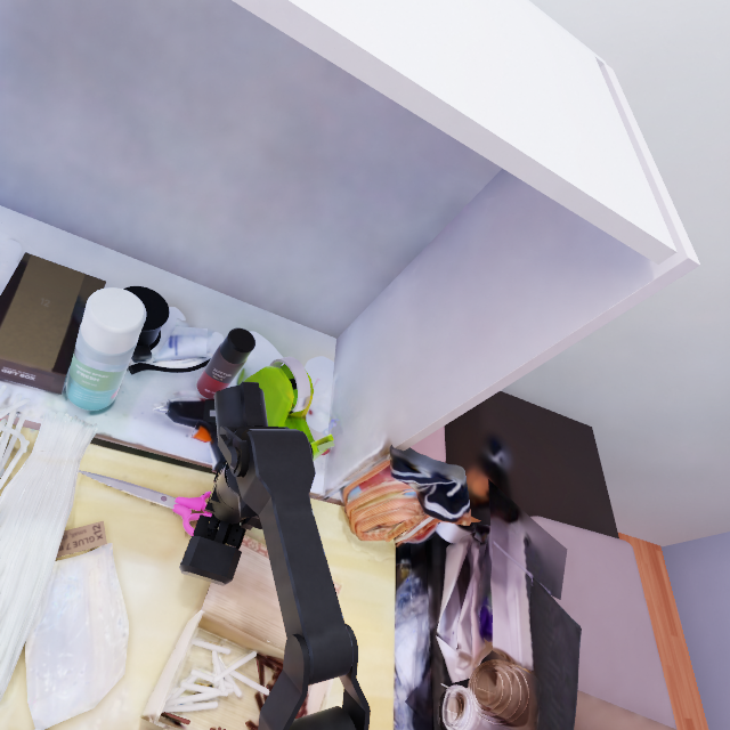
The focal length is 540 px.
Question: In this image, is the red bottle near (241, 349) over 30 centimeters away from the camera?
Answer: Yes

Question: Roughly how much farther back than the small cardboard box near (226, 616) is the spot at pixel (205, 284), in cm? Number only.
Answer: 25.8

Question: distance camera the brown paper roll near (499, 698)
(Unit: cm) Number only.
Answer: 67.3

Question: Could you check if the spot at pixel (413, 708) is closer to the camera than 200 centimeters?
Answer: Yes

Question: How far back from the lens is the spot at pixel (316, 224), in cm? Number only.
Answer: 79.9

